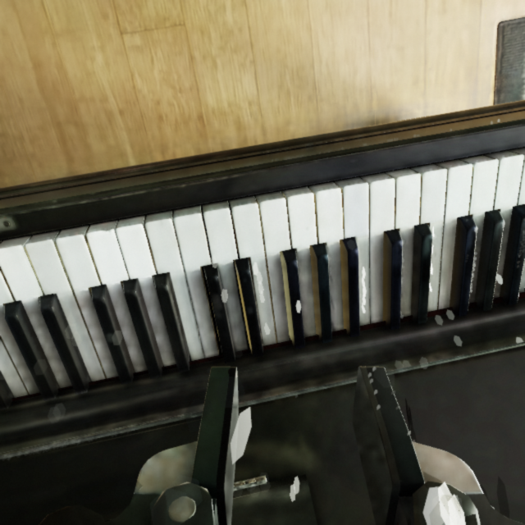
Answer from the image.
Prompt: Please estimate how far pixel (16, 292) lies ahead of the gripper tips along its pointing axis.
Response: Close to 0.219 m.

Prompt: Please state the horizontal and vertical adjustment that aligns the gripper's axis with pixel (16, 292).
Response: To line the gripper up with pixel (16, 292) in its own frame, it should move 0.212 m left and 0.095 m down.

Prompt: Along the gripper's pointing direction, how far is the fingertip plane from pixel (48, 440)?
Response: 0.171 m in the pointing direction.

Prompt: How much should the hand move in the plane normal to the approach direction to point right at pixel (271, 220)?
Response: The sideways and vertical offset from the gripper's axis to pixel (271, 220) is 0.002 m left and 0.045 m down.

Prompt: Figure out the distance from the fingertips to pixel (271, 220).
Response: Distance is 0.258 m.

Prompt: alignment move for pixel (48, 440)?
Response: The offset is 0.190 m left and 0.212 m down.

